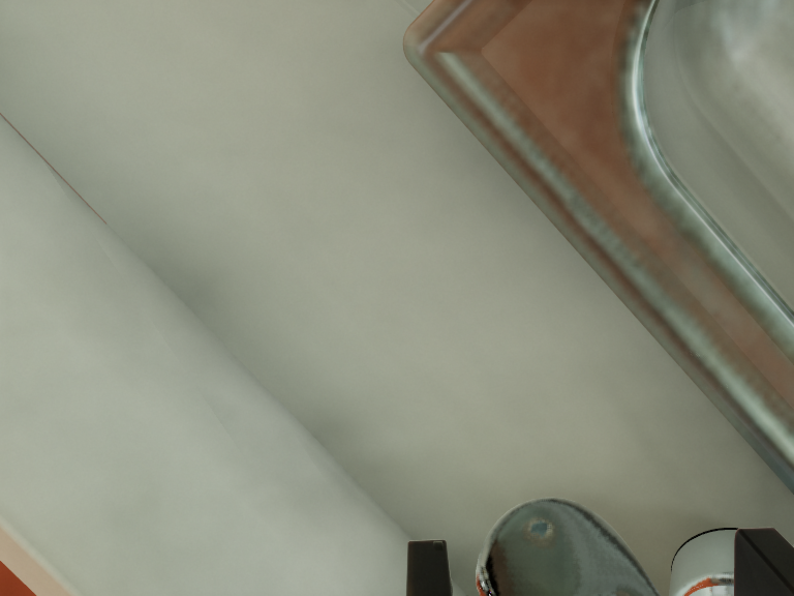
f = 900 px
left/right distance from the fingertips to pixel x=96, y=256
left: 13.7 centimeters
Please give the three-axis offset from the jaws to pixel x=140, y=175.
left: 12.2 centimeters, up: 7.0 centimeters, forward: 14.3 centimeters
Find the gripper displacement, left-right and up-down in the camera view, that aligns it with pixel x=60, y=294.
left: 14.2 centimeters, up: 3.4 centimeters
What depth would a depth sensor at the camera report for pixel x=96, y=256?
30.0 centimeters
